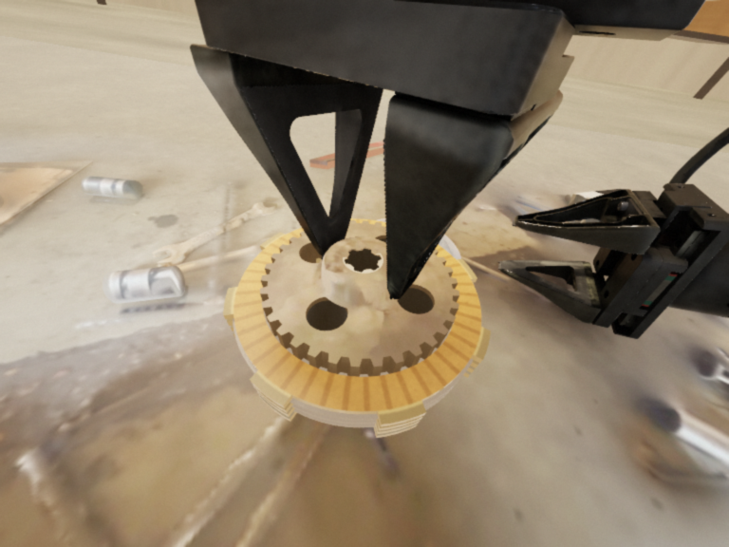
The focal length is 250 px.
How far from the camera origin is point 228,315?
10.3cm

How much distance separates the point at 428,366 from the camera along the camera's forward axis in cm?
9.3

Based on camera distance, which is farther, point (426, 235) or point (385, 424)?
point (385, 424)

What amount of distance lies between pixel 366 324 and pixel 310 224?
0.147 ft

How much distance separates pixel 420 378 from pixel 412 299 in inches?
1.58

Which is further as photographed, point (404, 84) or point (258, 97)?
point (258, 97)

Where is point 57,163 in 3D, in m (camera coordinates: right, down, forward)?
(-0.401, -0.143, 0.321)

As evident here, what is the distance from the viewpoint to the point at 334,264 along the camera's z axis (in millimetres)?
105

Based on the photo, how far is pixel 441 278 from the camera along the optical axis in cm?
11.6

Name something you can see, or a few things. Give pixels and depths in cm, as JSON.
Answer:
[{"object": "steel socket", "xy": [136, 283], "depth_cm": 18.5}, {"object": "tan cardboard sheet", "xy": [25, 189], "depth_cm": 27.9}, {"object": "open end spanner", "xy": [179, 250], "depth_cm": 23.9}, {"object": "yellow friction plate", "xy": [301, 381], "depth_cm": 8.6}]

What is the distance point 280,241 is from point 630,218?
8.73 inches

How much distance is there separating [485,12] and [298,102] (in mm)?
59

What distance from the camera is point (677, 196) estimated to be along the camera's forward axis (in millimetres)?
158

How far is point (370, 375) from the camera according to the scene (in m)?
0.09

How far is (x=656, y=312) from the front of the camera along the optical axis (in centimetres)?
17.2

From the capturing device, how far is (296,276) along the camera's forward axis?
111mm

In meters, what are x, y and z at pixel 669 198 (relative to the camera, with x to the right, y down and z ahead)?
(0.195, -0.047, 0.157)

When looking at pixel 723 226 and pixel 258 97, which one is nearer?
pixel 258 97
